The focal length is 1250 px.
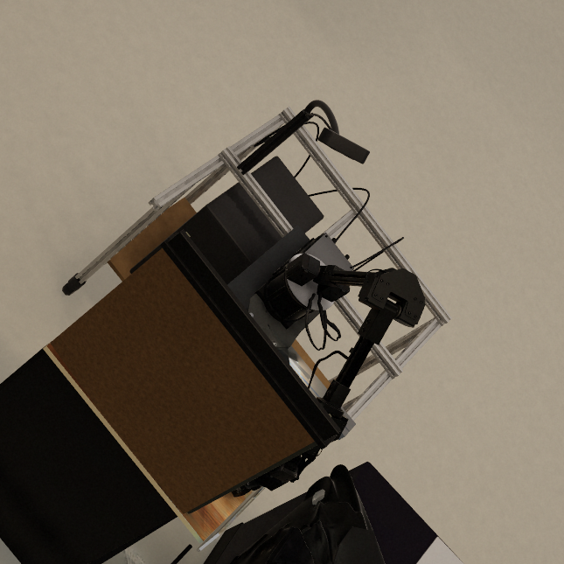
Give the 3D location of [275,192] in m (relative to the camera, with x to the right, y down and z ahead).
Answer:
(-0.012, -0.178, 2.491)

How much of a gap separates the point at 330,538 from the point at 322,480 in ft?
0.498

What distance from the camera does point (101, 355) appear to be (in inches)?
74.56

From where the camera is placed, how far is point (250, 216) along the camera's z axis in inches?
95.36

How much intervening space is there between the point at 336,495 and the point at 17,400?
57.2 cm

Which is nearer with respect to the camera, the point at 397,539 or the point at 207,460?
the point at 207,460

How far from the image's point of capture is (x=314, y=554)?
2.087 meters

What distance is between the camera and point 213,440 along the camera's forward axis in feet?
6.032

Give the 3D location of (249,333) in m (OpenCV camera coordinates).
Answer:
(-0.044, 0.070, 1.689)

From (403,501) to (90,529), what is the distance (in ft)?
1.917

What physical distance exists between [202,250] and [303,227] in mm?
214

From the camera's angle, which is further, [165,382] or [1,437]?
[1,437]

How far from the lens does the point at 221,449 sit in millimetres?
1839

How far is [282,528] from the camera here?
87.20 inches

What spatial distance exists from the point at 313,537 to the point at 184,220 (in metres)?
0.886

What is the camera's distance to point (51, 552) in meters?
2.240

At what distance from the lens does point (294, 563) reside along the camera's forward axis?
2027 mm

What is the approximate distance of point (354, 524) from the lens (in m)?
2.159

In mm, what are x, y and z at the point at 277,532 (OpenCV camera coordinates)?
(-8, 446, 2214)

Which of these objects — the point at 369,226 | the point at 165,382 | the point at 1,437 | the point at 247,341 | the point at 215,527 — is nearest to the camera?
the point at 247,341

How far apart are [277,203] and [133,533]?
0.744m

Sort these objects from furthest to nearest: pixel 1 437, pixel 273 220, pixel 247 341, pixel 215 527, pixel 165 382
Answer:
1. pixel 273 220
2. pixel 1 437
3. pixel 215 527
4. pixel 165 382
5. pixel 247 341

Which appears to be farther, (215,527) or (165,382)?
(215,527)
